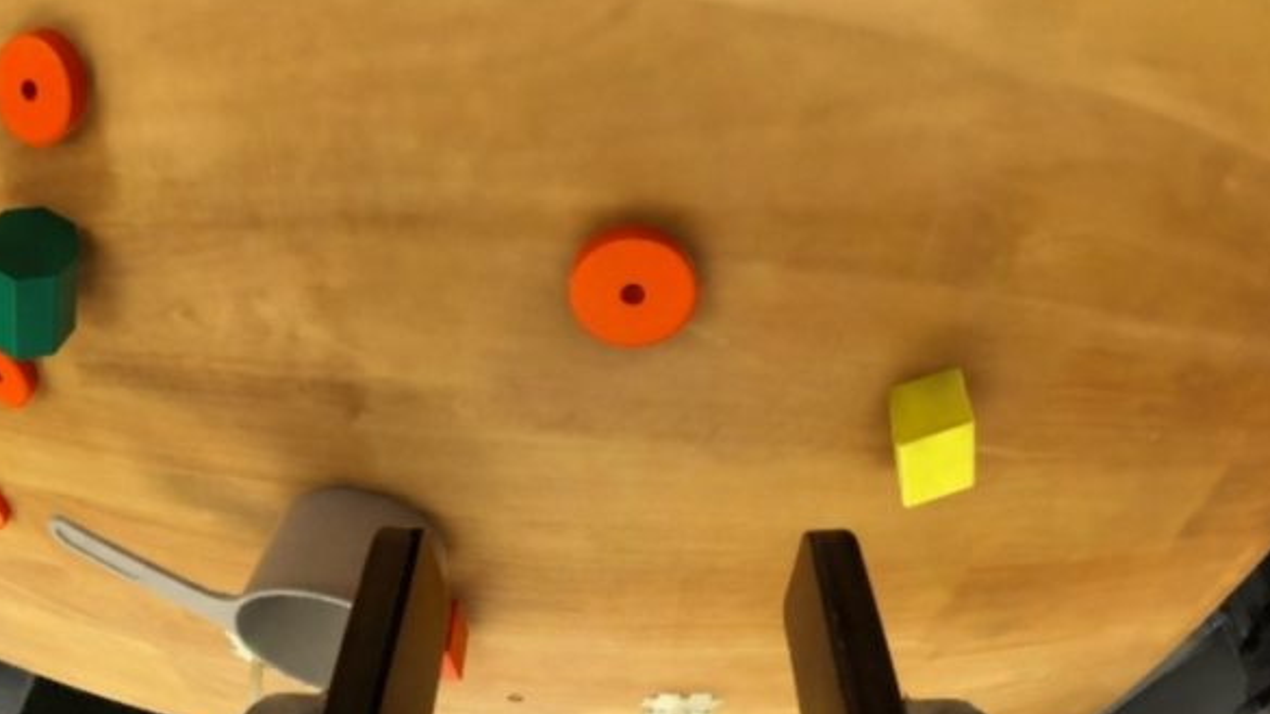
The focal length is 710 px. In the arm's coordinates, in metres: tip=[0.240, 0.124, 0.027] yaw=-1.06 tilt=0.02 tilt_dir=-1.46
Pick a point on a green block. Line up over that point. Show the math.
Green block: pixel (16, 265)
Spot straight below the gripper: (613, 199)
Gap right in the picture ≈ -0.189 m
Gap up in the picture ≈ 0.008 m (measured in the arm's xy plane; from this camera angle, the point appears below the landing spot)
Picture right, in the arm's axes = (cos(yaw), sin(yaw)) = (cos(-1.06), sin(-1.06)) = (0.489, -0.872)
Picture up, in the arm's axes = (-sin(yaw), cos(yaw)) = (0.872, 0.489)
Move = gap right × picture right + gap up × picture up = -0.189 × (0.489, -0.872) + 0.008 × (0.872, 0.489) = (-0.085, 0.169) m
Target = tip + move = (0.240, 0.124) + (-0.085, 0.169) = (0.155, 0.293) m
Length of the move = √((-0.085)² + 0.169²) = 0.189 m
Lined up to begin with (within 0.02 m)? 0.189 ≥ 0.02, so no
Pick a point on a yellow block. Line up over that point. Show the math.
Yellow block: pixel (947, 435)
Spot straight below the gripper: (613, 199)
Gap right in the picture ≈ 0.109 m
Gap up in the picture ≈ -0.067 m
Picture right, in the arm's axes = (cos(yaw), sin(yaw)) = (cos(-1.06), sin(-1.06)) = (0.489, -0.872)
Picture up, in the arm's axes = (-sin(yaw), cos(yaw)) = (0.872, 0.489)
Move = gap right × picture right + gap up × picture up = 0.109 × (0.489, -0.872) + (-0.067) × (0.872, 0.489) = (-0.005, -0.128) m
Target = tip + move = (0.240, 0.124) + (-0.005, -0.128) = (0.235, -0.004) m
Length of the move = √((-0.005)² + (-0.128)²) = 0.128 m
Lined up to begin with (within 0.02 m)? 0.128 ≥ 0.02, so no
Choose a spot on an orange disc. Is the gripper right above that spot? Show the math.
Orange disc: pixel (44, 68)
Spot straight below the gripper: (613, 199)
Gap right in the picture ≈ -0.169 m
Gap up in the picture ≈ 0.063 m
Picture right, in the arm's axes = (cos(yaw), sin(yaw)) = (cos(-1.06), sin(-1.06)) = (0.489, -0.872)
Picture up, in the arm's axes = (-sin(yaw), cos(yaw)) = (0.872, 0.489)
Move = gap right × picture right + gap up × picture up = -0.169 × (0.489, -0.872) + 0.063 × (0.872, 0.489) = (-0.028, 0.178) m
Target = tip + move = (0.240, 0.124) + (-0.028, 0.178) = (0.212, 0.302) m
Length of the move = √((-0.028)² + 0.178²) = 0.180 m
Lined up (within 0.02 m)? 0.180 ≥ 0.02, so no
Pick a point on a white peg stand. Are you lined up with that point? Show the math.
White peg stand: pixel (669, 712)
Spot straight below the gripper: (613, 199)
Gap right in the picture ≈ 0.030 m
Gap up in the picture ≈ -0.325 m
Picture right, in the arm's axes = (cos(yaw), sin(yaw)) = (cos(-1.06), sin(-1.06)) = (0.489, -0.872)
Picture up, in the arm's axes = (-sin(yaw), cos(yaw)) = (0.872, 0.489)
Move = gap right × picture right + gap up × picture up = 0.030 × (0.489, -0.872) + (-0.325) × (0.872, 0.489) = (-0.269, -0.185) m
Target = tip + move = (0.240, 0.124) + (-0.269, -0.185) = (-0.029, -0.061) m
Length of the move = √((-0.269)² + (-0.185)²) = 0.326 m
Lined up (within 0.02 m)? 0.326 ≥ 0.02, so no
